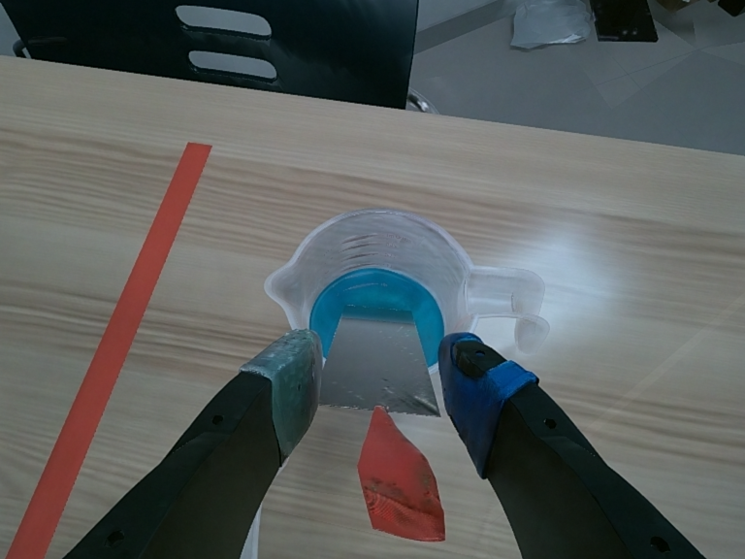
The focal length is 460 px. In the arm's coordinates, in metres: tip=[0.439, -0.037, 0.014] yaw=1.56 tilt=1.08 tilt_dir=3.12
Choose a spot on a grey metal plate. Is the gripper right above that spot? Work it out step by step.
Grey metal plate: at (379, 360)
Going straight down, the gripper lands at: (376, 375)
Error right in the image ≈ 0.001 m
Error up in the image ≈ 0.010 m
Image right, in the arm's axes = (cos(yaw), sin(yaw)) = (cos(1.56), sin(1.56)) = (0.011, 1.000)
Image up, in the arm's axes = (-sin(yaw), cos(yaw)) = (-1.000, 0.011)
Move = error right · image right + error up · image up = 0.001 · (0.011, 1.000) + 0.010 · (-1.000, 0.011) = (-0.010, 0.001) m
Target = tip + move = (0.439, -0.037) + (-0.010, 0.001) = (0.429, -0.036) m
Distance to move = √((-0.010)² + 0.001²) = 0.010 m
Lined up (within 0.02 m)? 0.010 < 0.02, so yes
